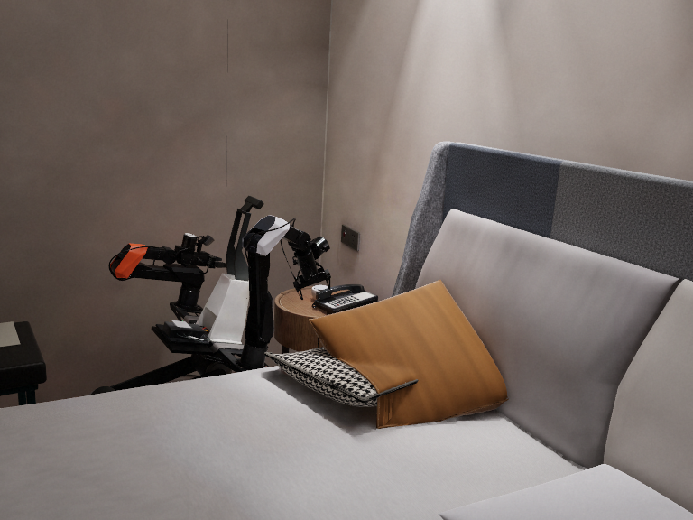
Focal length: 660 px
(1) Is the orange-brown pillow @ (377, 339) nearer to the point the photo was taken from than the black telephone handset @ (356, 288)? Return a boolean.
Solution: true
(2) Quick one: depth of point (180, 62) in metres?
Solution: It's about 2.87 metres away.
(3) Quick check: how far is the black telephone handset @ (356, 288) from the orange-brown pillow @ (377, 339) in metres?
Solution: Approximately 0.80 metres.
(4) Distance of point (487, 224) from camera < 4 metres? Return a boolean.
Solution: true
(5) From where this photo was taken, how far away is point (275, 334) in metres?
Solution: Roughly 2.70 metres from the viewpoint.
